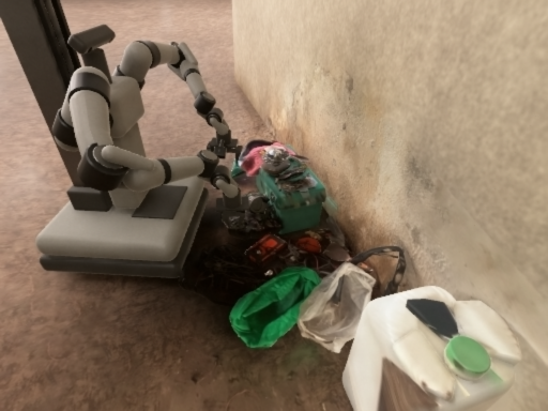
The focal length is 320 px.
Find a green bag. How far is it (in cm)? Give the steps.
Pixel: (277, 305)
Edge pixels: (238, 336), (314, 271)
Size in the image = √((314 − 238)² + (336 − 271)²) = 100 px
Real size ≈ 33.3 cm
Distance from the camera = focal length × real size ÷ size in the image = 320 × 33.3 ÷ 100 = 106.6 cm
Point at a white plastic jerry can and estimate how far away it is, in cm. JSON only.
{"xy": [386, 354], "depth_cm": 62.5}
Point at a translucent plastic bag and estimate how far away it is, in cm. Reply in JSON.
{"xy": [335, 328], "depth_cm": 91.1}
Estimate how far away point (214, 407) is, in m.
0.835
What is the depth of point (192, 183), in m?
1.302
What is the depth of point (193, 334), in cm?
99.4
